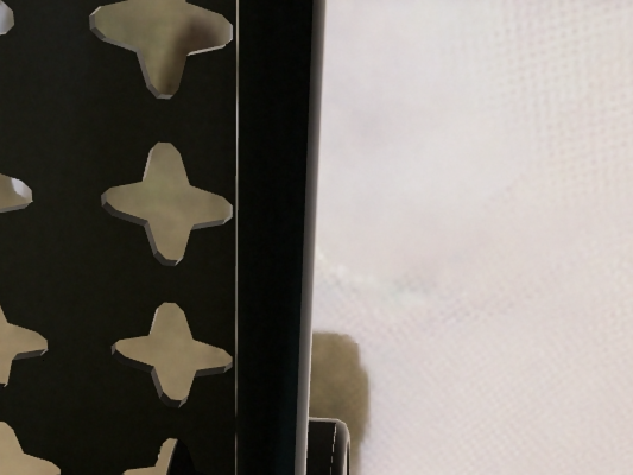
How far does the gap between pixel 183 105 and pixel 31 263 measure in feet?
0.101

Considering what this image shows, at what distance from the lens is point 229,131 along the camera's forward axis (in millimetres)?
103

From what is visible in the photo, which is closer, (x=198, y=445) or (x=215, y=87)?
(x=215, y=87)

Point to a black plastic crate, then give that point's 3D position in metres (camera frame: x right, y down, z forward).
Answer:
[254, 284], at (-0.004, 0.003, 0.050)

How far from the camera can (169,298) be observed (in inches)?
4.45

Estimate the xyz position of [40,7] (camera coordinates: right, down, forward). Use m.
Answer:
(-0.032, -0.026, 0.099)

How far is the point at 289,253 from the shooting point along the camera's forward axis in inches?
1.93

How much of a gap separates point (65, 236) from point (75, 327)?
0.013m

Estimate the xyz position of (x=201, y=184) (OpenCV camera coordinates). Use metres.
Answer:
(-0.014, -0.006, 0.106)

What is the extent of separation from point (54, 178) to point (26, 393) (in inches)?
1.32

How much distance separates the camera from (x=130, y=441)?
0.405ft

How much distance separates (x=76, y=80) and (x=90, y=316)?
3.2cm

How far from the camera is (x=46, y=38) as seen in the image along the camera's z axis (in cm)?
10.0

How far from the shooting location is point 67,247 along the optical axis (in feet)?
0.365

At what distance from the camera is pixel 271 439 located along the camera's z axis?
54 mm

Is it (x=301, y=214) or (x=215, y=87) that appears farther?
(x=215, y=87)

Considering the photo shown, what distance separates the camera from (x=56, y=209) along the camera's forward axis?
10.9 cm

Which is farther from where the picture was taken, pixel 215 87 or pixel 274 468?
pixel 215 87
